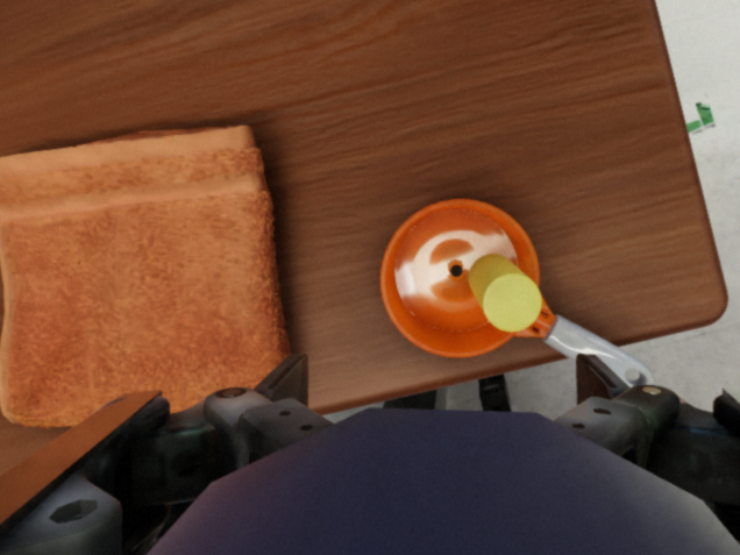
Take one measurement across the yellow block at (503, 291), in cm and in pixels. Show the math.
Physical size ≈ 2.9 cm
Edges: (479, 305), (529, 278)
Size in the image = √((529 − 479)² + (305 − 278)²) = 57 px
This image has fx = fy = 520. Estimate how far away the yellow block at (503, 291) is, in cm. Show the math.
Distance = focal length × physical size / size in the image = 520 × 2.9 / 57 = 26.5 cm
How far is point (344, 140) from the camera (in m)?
0.325
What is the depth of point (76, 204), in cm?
30.4
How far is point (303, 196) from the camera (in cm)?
32.7
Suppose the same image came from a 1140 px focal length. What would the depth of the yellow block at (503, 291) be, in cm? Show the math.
Distance = focal length × physical size / size in the image = 1140 × 2.9 / 57 = 58.0 cm
